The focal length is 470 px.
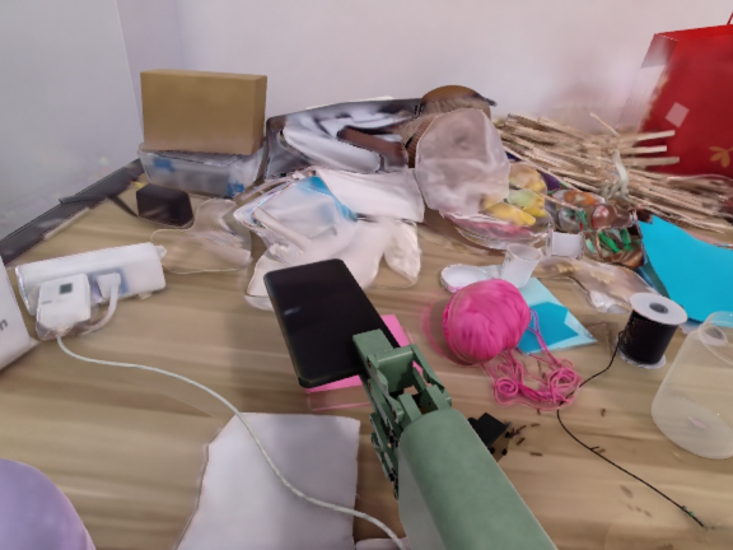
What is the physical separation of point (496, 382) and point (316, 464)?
0.20 metres

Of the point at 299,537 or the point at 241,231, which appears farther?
the point at 241,231

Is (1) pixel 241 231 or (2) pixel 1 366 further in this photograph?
(1) pixel 241 231

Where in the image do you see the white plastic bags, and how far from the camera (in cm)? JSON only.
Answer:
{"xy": [360, 204], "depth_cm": 69.0}

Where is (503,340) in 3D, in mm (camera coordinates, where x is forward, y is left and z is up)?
(484, -145, -69)

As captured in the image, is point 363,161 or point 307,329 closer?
point 307,329

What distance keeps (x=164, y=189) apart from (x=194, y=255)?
146mm

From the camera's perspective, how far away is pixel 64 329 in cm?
49.5

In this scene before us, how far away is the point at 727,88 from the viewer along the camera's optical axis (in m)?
0.78

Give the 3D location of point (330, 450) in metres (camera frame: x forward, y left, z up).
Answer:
(0.396, 0.029, -0.146)

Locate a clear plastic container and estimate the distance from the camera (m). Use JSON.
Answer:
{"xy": [726, 402], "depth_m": 0.366}

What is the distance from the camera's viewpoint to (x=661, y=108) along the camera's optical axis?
832 mm

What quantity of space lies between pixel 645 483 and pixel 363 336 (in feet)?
0.89

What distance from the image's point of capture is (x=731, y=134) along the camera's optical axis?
826mm

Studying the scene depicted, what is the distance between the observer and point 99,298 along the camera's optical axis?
0.55 meters

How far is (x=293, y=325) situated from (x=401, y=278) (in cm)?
25.7

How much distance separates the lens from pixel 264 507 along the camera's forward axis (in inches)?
13.88

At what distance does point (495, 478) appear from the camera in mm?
211

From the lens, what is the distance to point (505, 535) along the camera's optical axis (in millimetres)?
187

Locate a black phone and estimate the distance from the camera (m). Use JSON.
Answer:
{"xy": [323, 317], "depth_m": 0.398}
